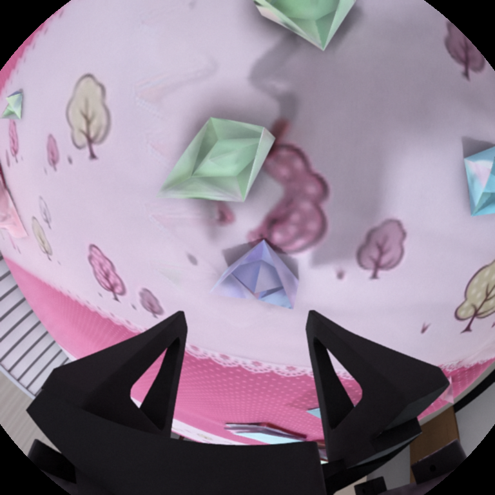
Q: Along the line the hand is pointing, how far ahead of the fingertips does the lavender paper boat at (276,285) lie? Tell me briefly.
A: 2.9 centimeters ahead.
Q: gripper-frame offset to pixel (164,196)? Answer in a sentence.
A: I'd say 4.1 centimeters left, 6.4 centimeters up and 1.5 centimeters forward.
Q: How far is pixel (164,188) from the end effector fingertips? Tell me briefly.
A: 8.2 centimeters.
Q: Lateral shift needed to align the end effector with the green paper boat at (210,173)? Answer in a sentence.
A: I'd say 2.0 centimeters left.
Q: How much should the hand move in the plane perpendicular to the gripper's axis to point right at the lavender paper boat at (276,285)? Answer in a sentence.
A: Move 1.9 centimeters right and 0.5 centimeters up.
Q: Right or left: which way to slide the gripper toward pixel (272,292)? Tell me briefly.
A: Looks like right.
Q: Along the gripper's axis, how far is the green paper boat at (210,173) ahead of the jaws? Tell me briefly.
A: Around 3.2 centimeters to go.
